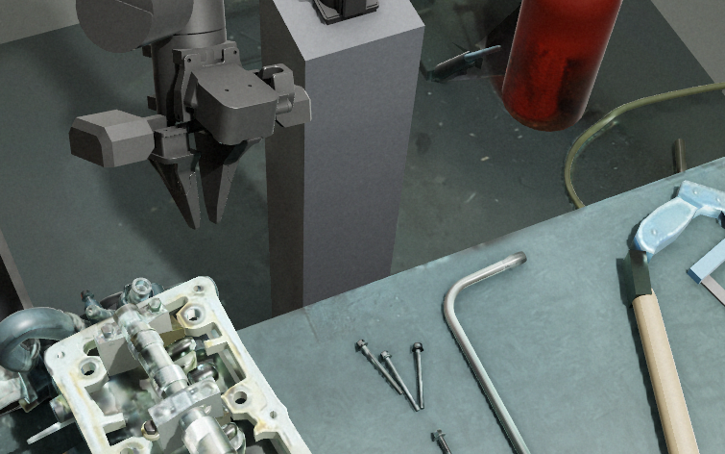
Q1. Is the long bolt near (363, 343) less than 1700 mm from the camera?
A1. yes

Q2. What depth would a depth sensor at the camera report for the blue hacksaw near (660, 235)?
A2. 1027 mm

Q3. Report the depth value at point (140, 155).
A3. 782 mm

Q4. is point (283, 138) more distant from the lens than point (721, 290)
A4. yes

